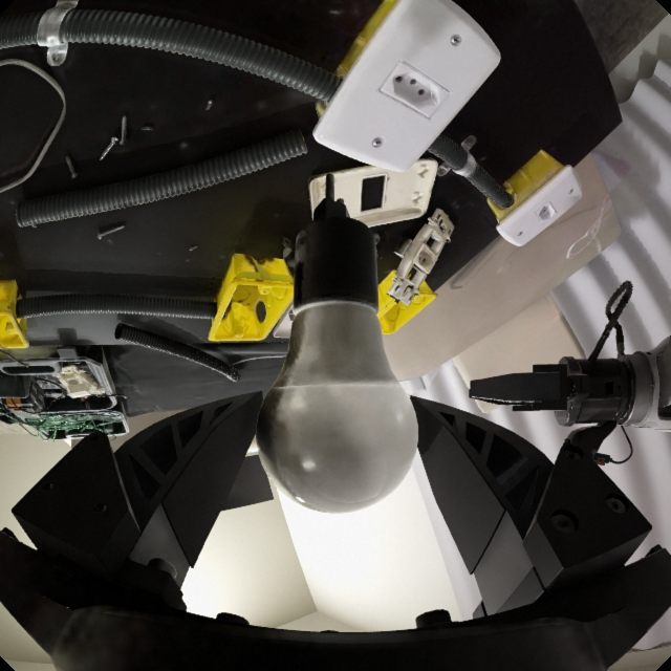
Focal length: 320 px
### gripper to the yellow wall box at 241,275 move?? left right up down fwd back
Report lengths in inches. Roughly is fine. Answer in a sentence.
It's 3in left, 1in up and 7in forward.

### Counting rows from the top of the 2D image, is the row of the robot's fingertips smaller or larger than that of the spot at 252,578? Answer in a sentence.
The row number is smaller for the robot's fingertips.

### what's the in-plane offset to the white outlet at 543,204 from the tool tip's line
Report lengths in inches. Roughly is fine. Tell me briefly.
About 9in right and 5in up.

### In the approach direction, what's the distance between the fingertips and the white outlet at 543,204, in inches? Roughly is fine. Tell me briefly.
8in or so.

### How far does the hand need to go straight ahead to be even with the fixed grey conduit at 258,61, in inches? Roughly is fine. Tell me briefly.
Approximately 2in.

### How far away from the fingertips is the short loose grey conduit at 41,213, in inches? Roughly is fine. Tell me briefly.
Roughly 10in.

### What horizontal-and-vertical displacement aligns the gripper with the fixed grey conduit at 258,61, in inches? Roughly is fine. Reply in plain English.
Needs 2in left and 7in up to point at the fixed grey conduit at 258,61.

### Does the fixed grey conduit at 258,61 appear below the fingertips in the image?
No.

